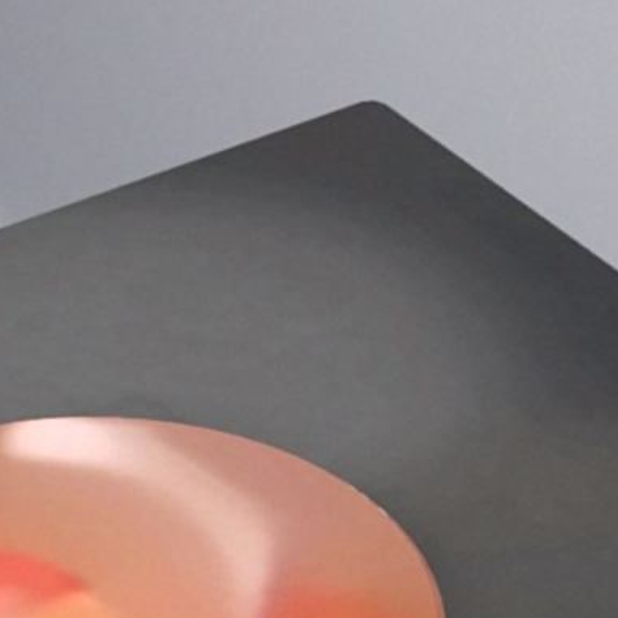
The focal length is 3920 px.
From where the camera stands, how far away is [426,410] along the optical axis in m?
0.532

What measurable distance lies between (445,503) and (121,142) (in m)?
0.224

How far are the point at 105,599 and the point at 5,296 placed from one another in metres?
0.093

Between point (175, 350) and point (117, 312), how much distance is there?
0.043ft

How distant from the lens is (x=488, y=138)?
614mm

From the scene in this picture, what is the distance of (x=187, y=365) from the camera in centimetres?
54.1

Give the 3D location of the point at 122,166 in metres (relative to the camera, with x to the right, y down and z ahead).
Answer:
(-0.035, -0.026, 0.726)

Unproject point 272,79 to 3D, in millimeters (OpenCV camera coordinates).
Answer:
(-6, -39, 667)

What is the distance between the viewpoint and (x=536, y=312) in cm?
55.2

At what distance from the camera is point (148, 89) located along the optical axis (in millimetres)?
708

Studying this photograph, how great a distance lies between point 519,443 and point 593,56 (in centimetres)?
8.0

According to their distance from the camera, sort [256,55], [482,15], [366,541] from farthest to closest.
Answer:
[256,55] > [482,15] > [366,541]

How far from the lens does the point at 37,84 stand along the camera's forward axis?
2.448 feet

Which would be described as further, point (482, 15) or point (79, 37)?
point (79, 37)

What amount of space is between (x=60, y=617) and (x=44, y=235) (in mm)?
111

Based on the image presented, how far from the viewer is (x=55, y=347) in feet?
1.789

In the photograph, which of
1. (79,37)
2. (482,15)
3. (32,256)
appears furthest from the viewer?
(79,37)

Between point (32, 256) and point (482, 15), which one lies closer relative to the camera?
point (32, 256)

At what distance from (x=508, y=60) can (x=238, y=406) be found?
95 millimetres

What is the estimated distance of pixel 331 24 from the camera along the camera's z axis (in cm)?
64.4

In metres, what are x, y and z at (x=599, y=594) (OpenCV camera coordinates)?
(0.037, 0.036, 0.497)

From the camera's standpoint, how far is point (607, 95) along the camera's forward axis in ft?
1.908
